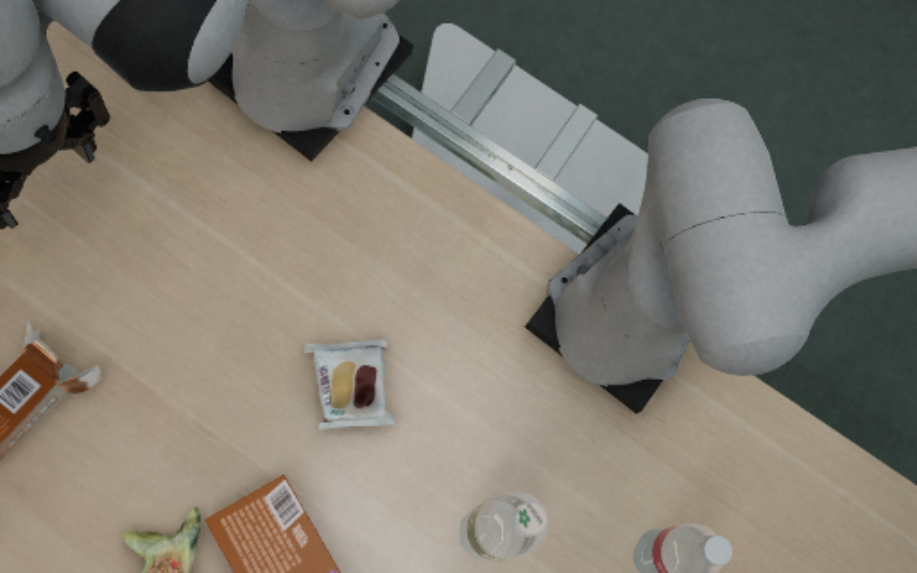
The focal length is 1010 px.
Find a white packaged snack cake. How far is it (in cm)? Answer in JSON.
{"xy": [355, 366], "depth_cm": 114.8}
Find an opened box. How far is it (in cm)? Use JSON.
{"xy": [27, 398], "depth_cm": 105.8}
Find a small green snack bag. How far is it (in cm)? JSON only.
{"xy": [181, 559], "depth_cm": 106.7}
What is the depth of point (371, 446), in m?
1.156
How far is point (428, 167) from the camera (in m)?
1.271
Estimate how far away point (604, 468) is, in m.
1.196
